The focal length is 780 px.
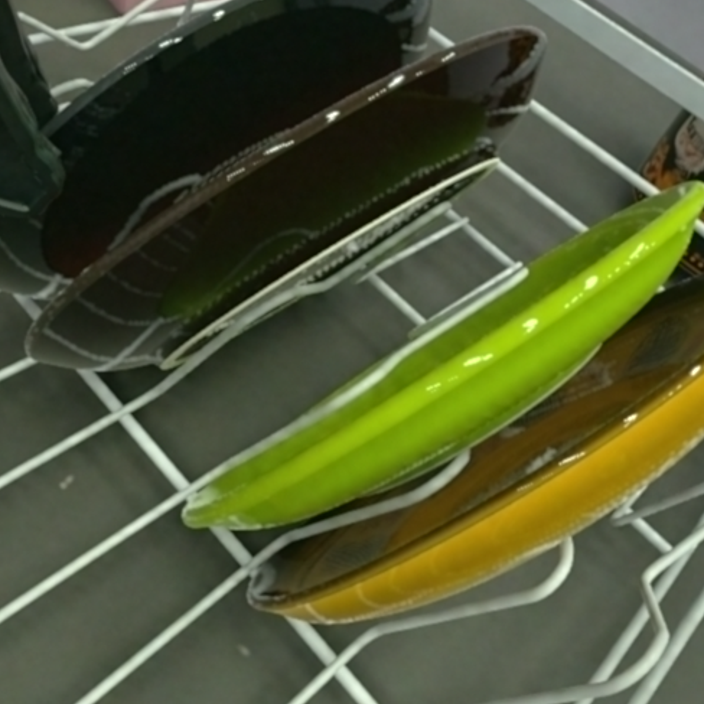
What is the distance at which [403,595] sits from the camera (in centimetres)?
14.2

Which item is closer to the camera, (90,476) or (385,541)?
(385,541)

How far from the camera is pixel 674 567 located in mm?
248

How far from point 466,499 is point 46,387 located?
13.9 centimetres

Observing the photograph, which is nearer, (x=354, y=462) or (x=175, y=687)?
(x=354, y=462)

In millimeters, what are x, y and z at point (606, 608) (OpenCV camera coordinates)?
(83, 83, 261)

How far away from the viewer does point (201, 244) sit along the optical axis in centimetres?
14.8

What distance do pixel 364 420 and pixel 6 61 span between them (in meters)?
0.110

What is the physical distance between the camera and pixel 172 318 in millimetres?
168

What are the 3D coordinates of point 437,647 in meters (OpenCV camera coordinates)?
(0.025, 0.087, 0.237)

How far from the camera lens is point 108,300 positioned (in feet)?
0.516

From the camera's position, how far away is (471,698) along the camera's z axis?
23.0 cm

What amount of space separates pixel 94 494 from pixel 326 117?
14.7 cm

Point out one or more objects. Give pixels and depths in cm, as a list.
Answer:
- white wire dish rack (654, 674): 19.0 cm

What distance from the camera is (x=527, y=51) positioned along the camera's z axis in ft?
0.569

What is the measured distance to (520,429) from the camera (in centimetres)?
24.8

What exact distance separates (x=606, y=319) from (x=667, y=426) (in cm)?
2.4

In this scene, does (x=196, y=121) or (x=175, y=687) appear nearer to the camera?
(x=196, y=121)
